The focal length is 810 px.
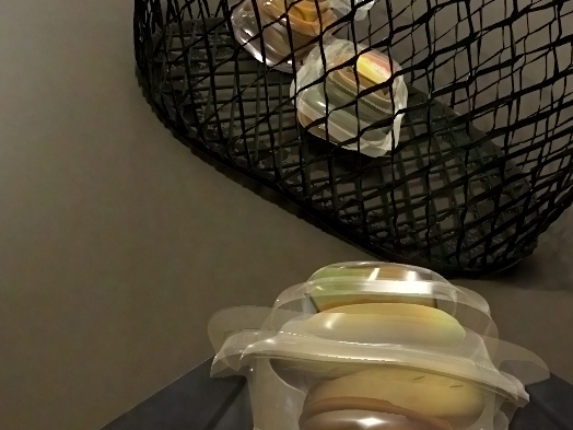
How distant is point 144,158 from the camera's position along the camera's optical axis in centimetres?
23.6

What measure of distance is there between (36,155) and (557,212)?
0.494 ft

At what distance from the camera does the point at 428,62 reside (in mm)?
184

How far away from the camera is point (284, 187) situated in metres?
0.239

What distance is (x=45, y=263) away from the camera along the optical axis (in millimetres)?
191

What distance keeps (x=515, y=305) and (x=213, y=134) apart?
10.6 cm

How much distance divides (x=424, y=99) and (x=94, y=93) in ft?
0.434

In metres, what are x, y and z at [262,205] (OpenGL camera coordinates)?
(-0.007, 0.003, -0.236)

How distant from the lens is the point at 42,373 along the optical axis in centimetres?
16.7

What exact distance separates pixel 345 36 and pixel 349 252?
0.495ft

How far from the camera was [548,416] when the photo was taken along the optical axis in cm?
8.7

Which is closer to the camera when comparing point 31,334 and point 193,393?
point 193,393

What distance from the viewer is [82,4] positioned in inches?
11.68

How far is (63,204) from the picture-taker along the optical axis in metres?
0.209

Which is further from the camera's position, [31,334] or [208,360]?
[31,334]

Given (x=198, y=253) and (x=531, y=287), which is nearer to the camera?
(x=198, y=253)

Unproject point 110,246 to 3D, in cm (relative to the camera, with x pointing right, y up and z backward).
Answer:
(-4.3, -0.8, -20.2)
